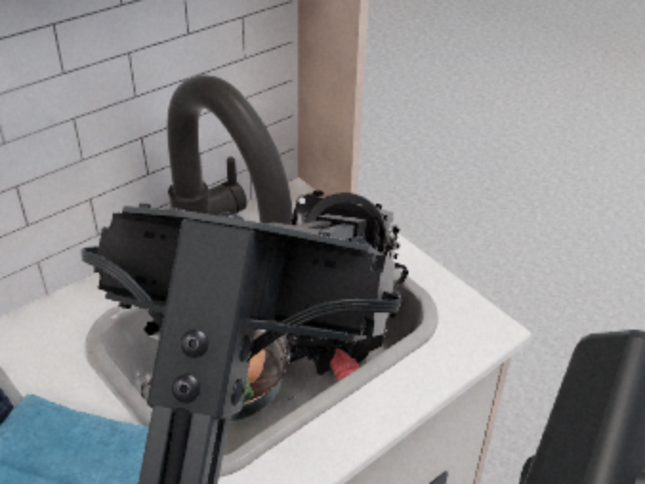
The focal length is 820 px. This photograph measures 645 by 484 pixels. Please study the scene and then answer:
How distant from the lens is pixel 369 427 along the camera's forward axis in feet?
1.918

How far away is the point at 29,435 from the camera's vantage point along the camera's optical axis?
0.566 metres

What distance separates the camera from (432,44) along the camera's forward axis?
2.428 m

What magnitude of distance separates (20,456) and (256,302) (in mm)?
352

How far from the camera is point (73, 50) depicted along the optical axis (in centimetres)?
57.6

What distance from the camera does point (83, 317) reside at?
2.170 feet

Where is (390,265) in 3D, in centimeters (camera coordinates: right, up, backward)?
(2.5, -0.9, -30.4)

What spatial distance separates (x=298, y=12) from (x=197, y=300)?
1.552 ft

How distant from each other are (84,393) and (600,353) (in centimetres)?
47.0

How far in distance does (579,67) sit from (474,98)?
386 mm

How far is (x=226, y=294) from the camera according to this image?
261 millimetres

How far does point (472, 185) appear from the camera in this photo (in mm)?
1913

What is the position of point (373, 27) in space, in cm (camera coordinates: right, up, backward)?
(15.7, 65.8, -249.9)

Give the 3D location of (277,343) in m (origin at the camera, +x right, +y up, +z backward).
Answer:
(-0.036, -0.085, -0.695)

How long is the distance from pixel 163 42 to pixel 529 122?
1.650 metres

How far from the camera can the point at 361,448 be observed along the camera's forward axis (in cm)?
57.2

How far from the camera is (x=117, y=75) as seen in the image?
0.609 m
